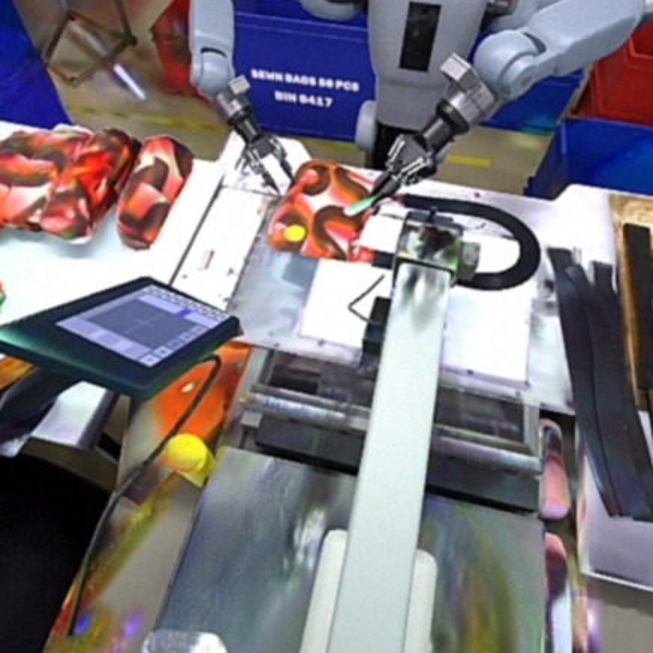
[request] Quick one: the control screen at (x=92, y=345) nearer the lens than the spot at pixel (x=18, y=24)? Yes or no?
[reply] yes
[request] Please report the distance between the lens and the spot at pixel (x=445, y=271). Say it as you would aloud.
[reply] eighty-seven centimetres
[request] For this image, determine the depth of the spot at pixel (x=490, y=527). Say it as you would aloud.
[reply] eighty-five centimetres
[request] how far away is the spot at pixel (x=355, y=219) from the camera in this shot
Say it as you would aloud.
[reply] one hundred twenty-one centimetres
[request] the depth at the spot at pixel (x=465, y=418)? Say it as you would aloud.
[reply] ninety-nine centimetres
